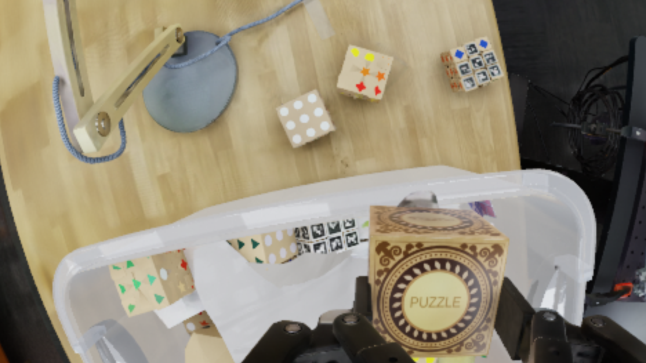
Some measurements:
Distance from the jaw tips to the wooden cube located at [366, 69] along the approach axis? (Unit: mm)
=> Approximately 304 mm.
By how much should the gripper move forward to bring its tips level with the cube located at [478, 66]? (Unit: mm)
=> Approximately 308 mm.
Looking at the image, how far left or right of the fingertips is the cube located at [478, 66]? (Unit: mm)
=> Right: 108 mm.
